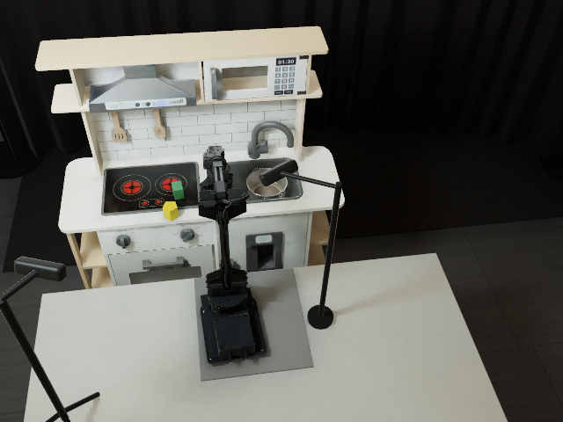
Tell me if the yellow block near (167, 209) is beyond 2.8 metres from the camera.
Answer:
No
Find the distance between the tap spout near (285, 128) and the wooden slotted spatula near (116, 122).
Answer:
0.48 metres
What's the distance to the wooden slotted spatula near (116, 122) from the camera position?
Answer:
1.68 metres
